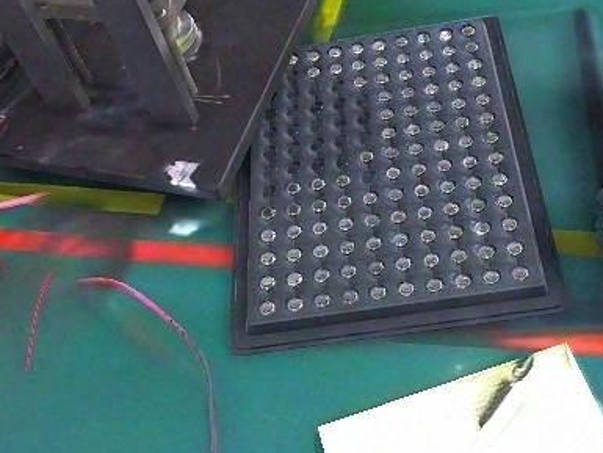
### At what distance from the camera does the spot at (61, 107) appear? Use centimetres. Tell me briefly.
About 69.1 cm from the camera.

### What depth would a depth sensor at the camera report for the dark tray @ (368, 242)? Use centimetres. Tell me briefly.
Approximately 57.4 cm.

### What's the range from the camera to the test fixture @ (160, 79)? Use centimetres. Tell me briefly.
61.5 cm.

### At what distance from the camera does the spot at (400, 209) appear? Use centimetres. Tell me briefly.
Around 58.8 cm.

